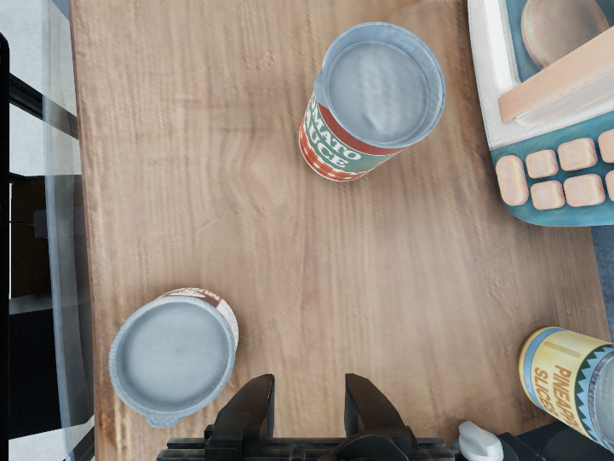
1. For this image, determine the depth of the stove knob located at x=473, y=437. In meters, please. Number only.
0.212
2. For this image, determine the depth of the surface at x=464, y=314. In meters, please. Number only.
0.234
3. For this image, determine the depth of the tomato sauce can located at x=339, y=154. In meters, please. Number only.
0.165
4. For this image, determine the depth of the surface at x=282, y=352. In meters, please. Number only.
0.212
5. For this image, determine the depth of the surface at x=380, y=191. In meters, please. Number only.
0.226
6. For this image, determine the depth of the surface at x=226, y=262. In meters, please. Number only.
0.208
7. Which of the surface at x=149, y=295 and the surface at x=532, y=320 is at the front, depth-wise?
surface at x=149, y=295
8. Give the depth of the surface at x=490, y=20 relative to the camera. In meters, please. Number only.
0.214
